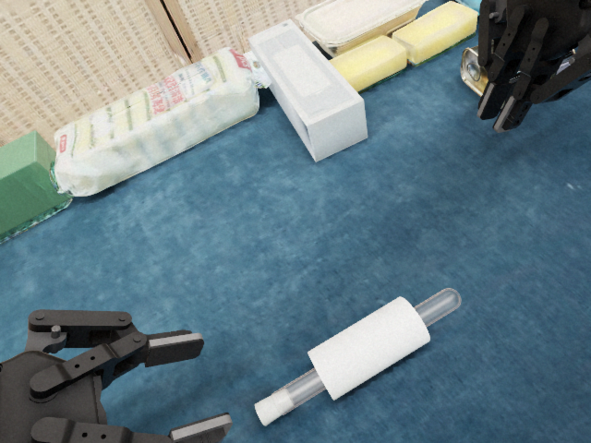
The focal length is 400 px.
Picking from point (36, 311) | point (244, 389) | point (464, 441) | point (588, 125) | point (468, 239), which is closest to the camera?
point (36, 311)

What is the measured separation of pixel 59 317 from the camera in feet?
0.836

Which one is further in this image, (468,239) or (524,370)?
(468,239)

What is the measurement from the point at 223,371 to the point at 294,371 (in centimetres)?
7.3

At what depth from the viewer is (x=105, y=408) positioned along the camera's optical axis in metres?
0.413

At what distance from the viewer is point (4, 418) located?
204mm

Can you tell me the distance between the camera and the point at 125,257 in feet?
1.732

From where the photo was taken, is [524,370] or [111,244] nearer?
[524,370]

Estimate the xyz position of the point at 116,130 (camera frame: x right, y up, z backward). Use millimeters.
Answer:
(-255, 130, -577)

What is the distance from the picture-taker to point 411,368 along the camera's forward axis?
362 mm

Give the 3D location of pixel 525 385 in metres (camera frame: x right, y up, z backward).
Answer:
(0.189, -0.135, -0.333)

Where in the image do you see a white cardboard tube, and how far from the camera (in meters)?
(344,355), 0.335 meters

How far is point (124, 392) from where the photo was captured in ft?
1.371

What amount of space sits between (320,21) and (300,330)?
0.481 metres

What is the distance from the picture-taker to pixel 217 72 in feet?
1.965

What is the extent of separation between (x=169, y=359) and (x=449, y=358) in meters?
0.239

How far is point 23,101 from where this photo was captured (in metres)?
0.859

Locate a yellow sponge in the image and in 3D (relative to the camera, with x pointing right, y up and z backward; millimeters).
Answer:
[419,48], at (177, 247, -577)

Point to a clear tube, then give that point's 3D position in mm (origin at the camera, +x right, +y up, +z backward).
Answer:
[291, 401], at (-4, -155, -348)

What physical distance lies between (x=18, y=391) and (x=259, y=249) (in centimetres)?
29.2
